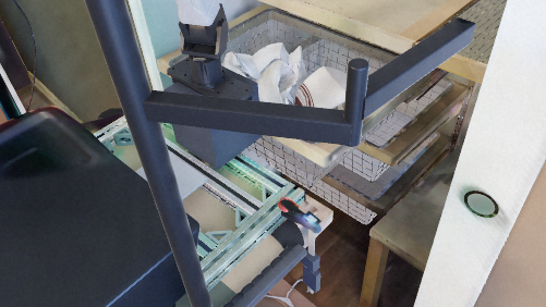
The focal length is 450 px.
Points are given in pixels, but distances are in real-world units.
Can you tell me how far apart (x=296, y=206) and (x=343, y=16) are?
51.6 centimetres

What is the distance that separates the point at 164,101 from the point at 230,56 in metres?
0.947

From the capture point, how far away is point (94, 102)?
6.613ft

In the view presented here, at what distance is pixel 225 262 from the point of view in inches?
31.50

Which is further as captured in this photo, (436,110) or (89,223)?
(436,110)

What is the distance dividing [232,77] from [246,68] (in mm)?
392

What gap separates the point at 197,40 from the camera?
33.57 inches

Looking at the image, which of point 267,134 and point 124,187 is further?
point 124,187

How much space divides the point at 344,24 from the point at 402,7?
0.157 meters

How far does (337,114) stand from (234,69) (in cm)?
96.3

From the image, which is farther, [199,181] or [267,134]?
[199,181]

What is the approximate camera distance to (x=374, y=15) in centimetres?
111.3

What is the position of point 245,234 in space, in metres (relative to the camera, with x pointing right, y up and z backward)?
(-0.052, -0.154, -0.856)

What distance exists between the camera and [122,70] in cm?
38.2

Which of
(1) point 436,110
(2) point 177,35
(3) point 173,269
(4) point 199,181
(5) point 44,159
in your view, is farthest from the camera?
(1) point 436,110

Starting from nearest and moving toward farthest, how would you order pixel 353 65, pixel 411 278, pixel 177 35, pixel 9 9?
pixel 353 65, pixel 177 35, pixel 411 278, pixel 9 9

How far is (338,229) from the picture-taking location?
1.919 m

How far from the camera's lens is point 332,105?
46.11 inches

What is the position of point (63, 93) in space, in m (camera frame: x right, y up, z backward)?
(-1.126, 0.325, -2.384)

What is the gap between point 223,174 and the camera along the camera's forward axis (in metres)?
1.008

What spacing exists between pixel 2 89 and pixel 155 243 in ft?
1.608

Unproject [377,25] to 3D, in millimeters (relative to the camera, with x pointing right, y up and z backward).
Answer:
(245, 301, -1076)

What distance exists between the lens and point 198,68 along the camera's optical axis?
867 millimetres
